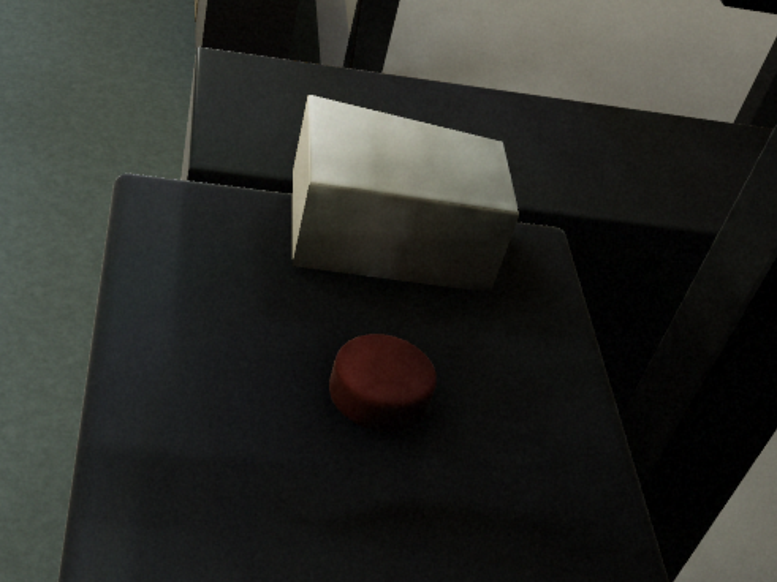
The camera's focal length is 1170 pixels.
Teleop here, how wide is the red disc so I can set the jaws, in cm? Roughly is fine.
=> 5 centimeters.
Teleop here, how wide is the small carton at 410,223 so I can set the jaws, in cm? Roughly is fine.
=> 12 centimeters.
